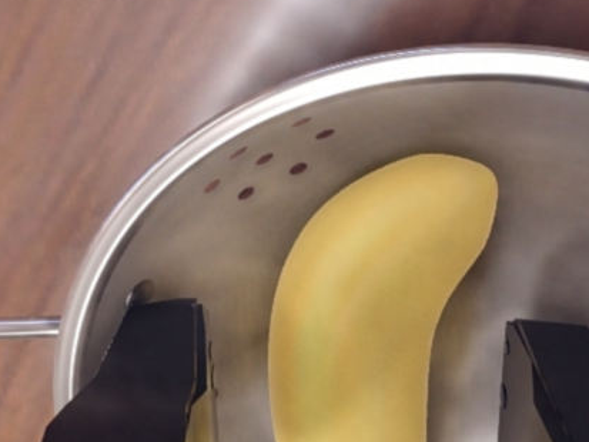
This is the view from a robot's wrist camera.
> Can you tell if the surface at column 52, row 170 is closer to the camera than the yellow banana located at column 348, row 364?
No.
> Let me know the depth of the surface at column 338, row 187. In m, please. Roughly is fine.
Maybe 0.13 m.
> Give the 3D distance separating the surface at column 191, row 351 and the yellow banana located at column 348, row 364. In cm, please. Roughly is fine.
Around 2 cm.
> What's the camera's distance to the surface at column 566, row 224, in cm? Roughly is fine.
13 cm.
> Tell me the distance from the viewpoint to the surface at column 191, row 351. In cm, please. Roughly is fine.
11 cm, roughly.
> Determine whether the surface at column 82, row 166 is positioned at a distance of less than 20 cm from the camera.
Yes.
